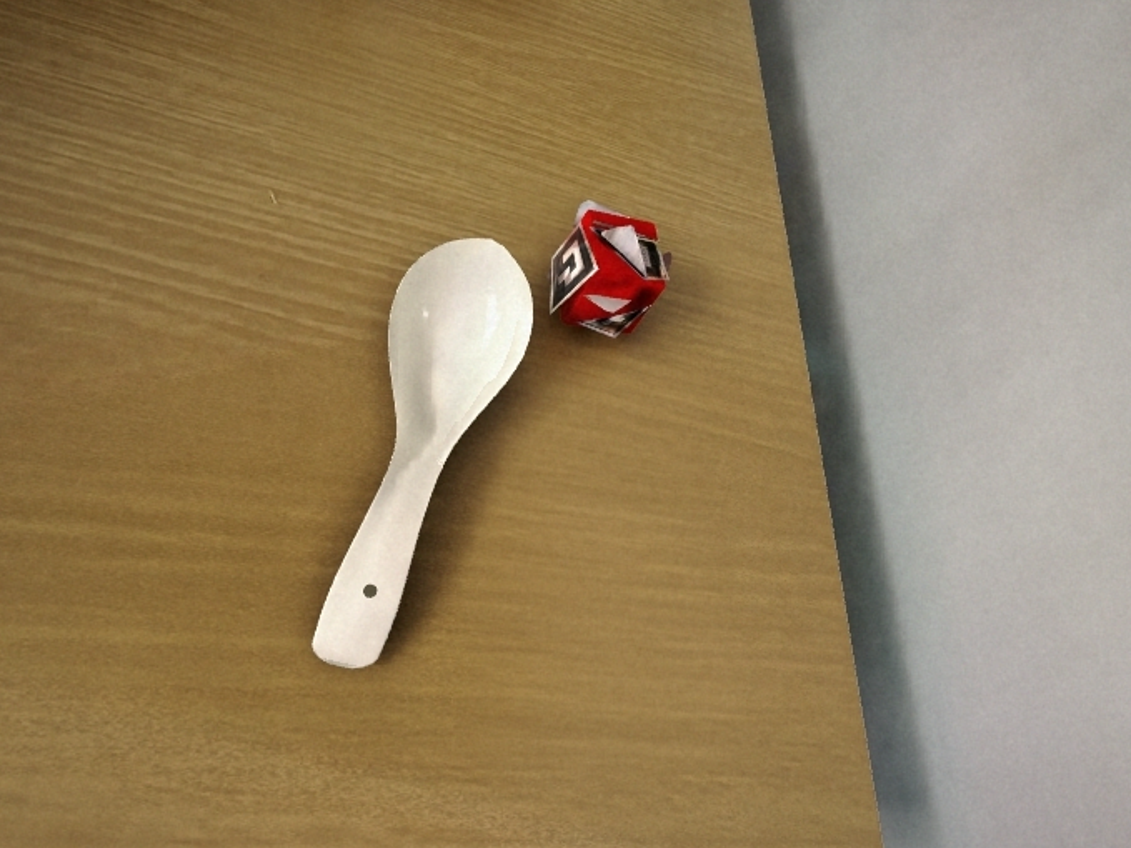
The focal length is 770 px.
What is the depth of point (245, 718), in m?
0.196
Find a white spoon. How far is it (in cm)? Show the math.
Location: (438, 345)
Endpoints: (384, 644), (480, 238)
Apparent size = sqrt((480 - 384)^2 + (644 - 238)^2) = 417 px
True size ≈ 13.3 cm
Distance = focal length * true size / apparent size = 770 * 13.3 / 417 = 24.6 cm
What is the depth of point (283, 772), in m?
0.194
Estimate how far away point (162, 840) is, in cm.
18.0
